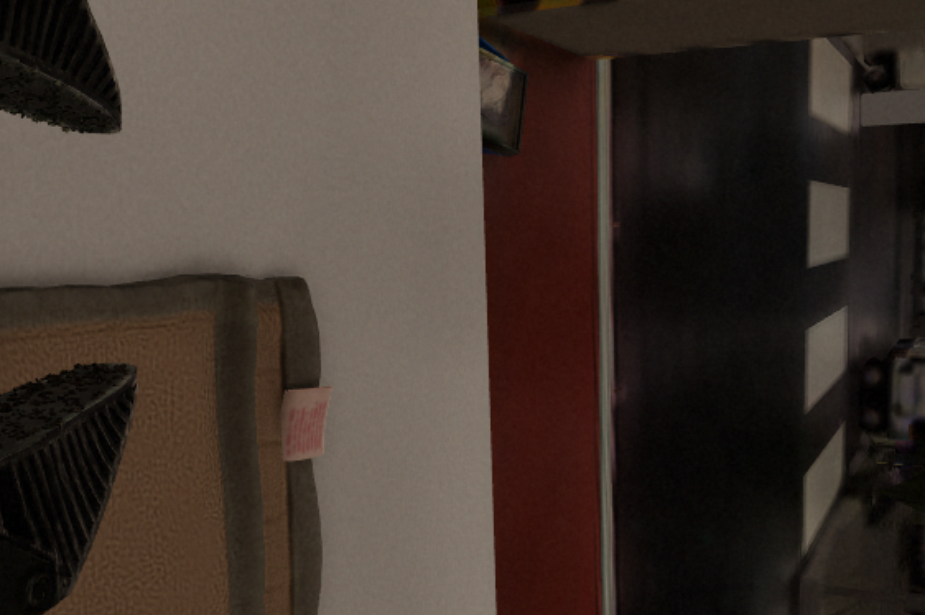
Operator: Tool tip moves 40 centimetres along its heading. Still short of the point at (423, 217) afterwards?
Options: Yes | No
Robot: No
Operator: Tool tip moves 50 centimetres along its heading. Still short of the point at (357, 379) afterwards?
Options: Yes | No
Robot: No
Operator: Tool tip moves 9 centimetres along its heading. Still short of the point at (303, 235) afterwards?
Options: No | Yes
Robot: Yes
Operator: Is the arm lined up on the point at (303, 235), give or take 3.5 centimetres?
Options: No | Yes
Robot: Yes
